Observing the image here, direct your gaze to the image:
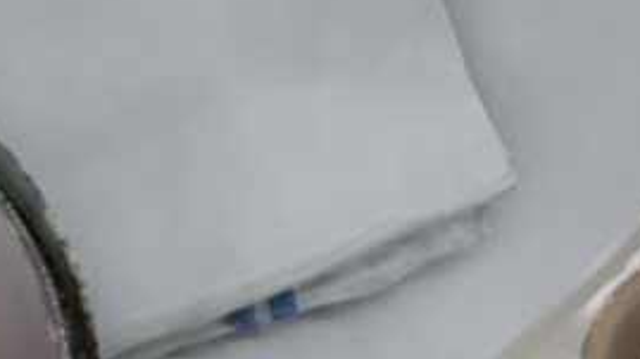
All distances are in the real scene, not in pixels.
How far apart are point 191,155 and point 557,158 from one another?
0.145 meters

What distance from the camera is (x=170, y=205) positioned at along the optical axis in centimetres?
29.9

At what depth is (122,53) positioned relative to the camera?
29.3 centimetres

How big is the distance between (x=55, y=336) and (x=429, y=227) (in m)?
0.142

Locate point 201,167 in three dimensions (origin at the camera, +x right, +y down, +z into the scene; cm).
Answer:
(-3.7, -0.4, 30.2)

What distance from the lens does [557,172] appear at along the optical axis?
365 mm

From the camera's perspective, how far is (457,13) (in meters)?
0.345

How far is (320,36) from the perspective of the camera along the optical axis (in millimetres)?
313

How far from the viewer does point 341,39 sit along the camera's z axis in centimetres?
31.6

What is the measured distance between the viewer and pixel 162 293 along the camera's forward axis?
298mm

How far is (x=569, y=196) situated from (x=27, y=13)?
20.7cm

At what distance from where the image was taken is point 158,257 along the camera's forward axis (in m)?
0.298

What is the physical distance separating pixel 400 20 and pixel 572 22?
0.255 ft

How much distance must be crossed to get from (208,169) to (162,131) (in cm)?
1.8

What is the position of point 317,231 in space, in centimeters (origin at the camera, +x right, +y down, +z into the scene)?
(-0.1, 1.7, 30.7)

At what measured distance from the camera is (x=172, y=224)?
0.980 feet

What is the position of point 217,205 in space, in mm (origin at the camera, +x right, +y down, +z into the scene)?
(-32, 8, 302)
